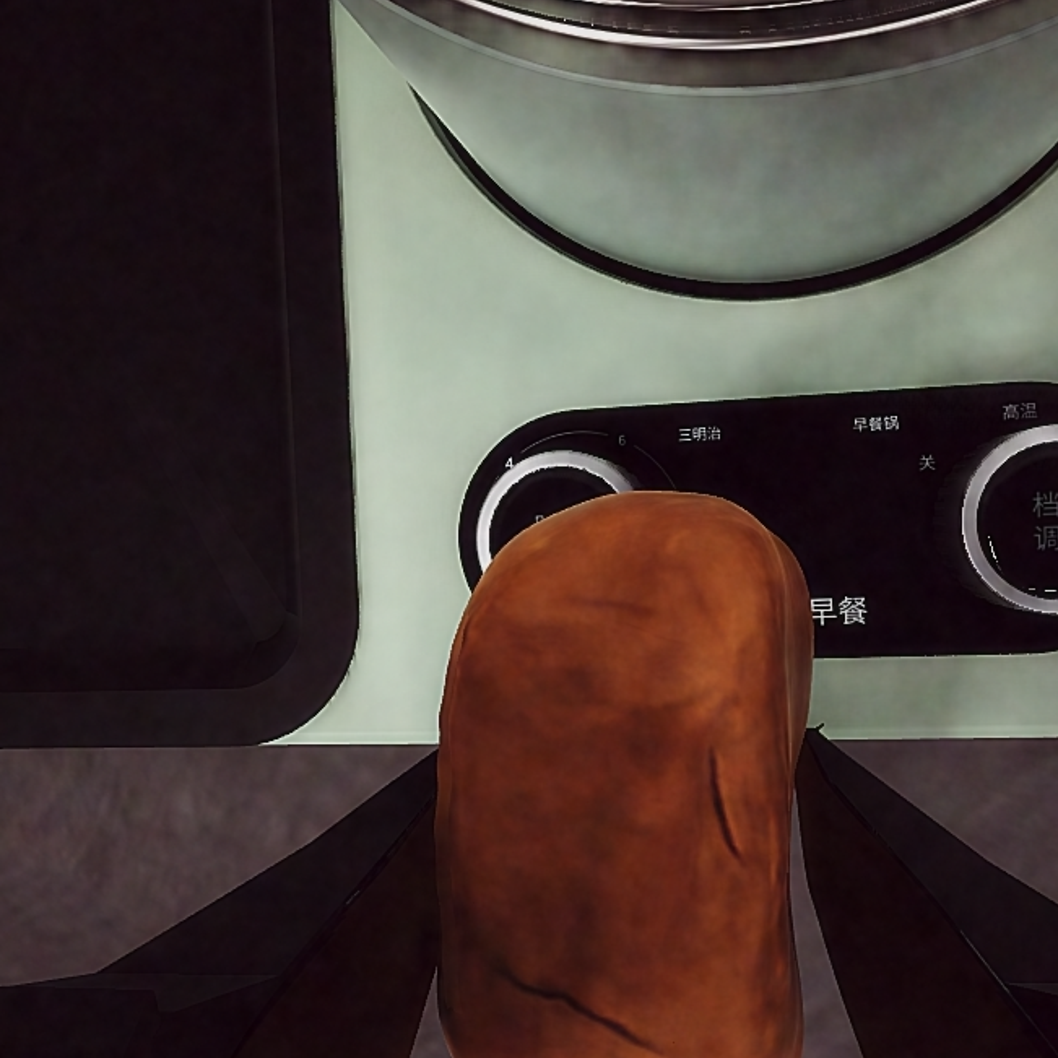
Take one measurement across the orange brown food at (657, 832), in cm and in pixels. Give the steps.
Actual size: about 4.1 cm
Edge pixels: (434, 827), (791, 836)
Size in pixels = sqrt((791 - 434)^2 + (836 - 827)^2) = 357 px
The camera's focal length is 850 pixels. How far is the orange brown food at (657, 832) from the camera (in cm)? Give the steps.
Depth = focal length * actual size / size in pixels = 850 * 4.1 / 357 = 9.8 cm
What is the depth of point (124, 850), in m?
0.25
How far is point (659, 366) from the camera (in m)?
0.17
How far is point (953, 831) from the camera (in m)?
0.22
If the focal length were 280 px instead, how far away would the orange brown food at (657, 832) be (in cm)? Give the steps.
Depth = focal length * actual size / size in pixels = 280 * 4.1 / 357 = 3.2 cm
